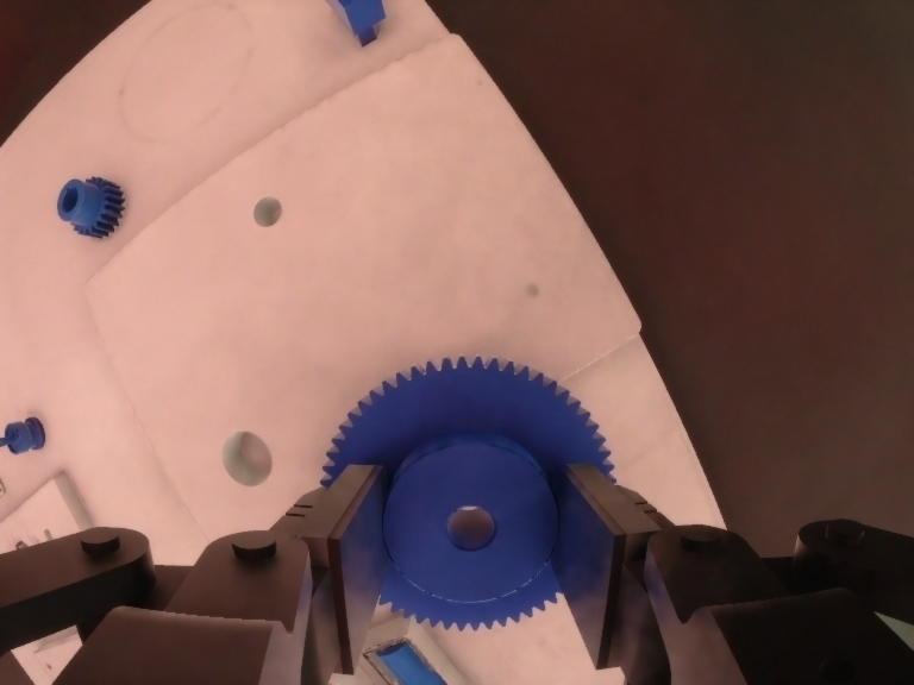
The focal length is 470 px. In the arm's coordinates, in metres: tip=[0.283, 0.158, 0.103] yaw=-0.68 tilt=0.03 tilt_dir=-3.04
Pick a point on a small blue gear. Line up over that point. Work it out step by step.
Small blue gear: at (98, 200)
Where the gripper would land: (469, 448)
Gap right in the image ≈ -0.128 m
Gap up in the image ≈ 0.083 m
Image right, in the arm's axes = (cos(yaw), sin(yaw)) = (cos(-0.68), sin(-0.68)) = (0.778, -0.629)
Image up, in the arm's axes = (-sin(yaw), cos(yaw)) = (0.629, 0.778)
Move = gap right × image right + gap up × image up = -0.128 × (0.778, -0.629) + 0.083 × (0.629, 0.778) = (-0.047, 0.145) m
Goal = tip + move = (0.283, 0.158) + (-0.047, 0.145) = (0.236, 0.303) m
Distance to move = √((-0.047)² + 0.145²) = 0.152 m
Lined up already (within 0.02 m)? 0.152 ≥ 0.02, so no
